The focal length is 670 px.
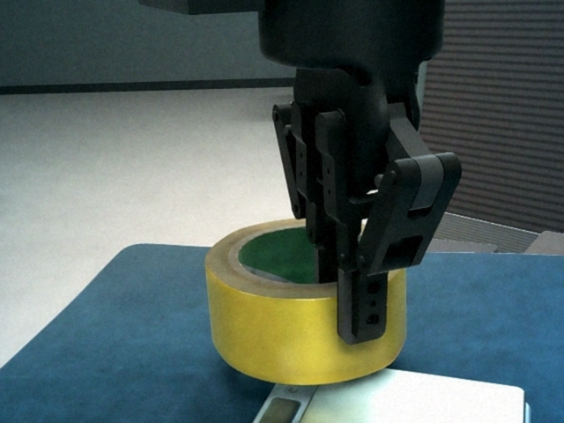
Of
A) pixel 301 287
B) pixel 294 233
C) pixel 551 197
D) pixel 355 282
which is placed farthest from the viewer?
pixel 551 197

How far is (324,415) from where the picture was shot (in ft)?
1.01

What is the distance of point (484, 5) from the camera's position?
1.26 metres

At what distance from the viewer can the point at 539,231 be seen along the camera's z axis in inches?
47.94

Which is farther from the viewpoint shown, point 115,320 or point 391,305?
point 115,320

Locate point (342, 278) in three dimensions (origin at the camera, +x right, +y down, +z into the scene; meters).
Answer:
(0.026, 0.029, 0.295)

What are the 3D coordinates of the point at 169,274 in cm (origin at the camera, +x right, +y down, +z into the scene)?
(-8.5, 4.8, 50.7)

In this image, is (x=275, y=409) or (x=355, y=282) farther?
(x=275, y=409)

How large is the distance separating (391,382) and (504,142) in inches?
39.80

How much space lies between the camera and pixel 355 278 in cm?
29.1

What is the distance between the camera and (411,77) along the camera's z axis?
0.824 feet

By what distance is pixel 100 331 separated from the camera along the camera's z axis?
430 mm

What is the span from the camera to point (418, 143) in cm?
24.4

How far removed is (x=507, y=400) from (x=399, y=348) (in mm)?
56

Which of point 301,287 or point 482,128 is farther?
point 482,128

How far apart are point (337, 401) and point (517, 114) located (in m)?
1.03

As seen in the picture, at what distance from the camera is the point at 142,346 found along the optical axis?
40.9cm

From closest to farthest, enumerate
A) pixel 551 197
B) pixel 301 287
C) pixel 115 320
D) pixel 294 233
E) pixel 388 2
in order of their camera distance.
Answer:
1. pixel 388 2
2. pixel 301 287
3. pixel 294 233
4. pixel 115 320
5. pixel 551 197

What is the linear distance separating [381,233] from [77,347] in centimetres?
24.0

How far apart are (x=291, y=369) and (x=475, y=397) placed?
87mm

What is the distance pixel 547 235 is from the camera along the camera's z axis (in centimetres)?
114.3

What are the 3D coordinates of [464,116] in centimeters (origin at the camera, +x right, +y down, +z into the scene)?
(35.4, -18.4, 130.4)

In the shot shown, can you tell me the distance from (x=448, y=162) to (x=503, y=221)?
1089 millimetres
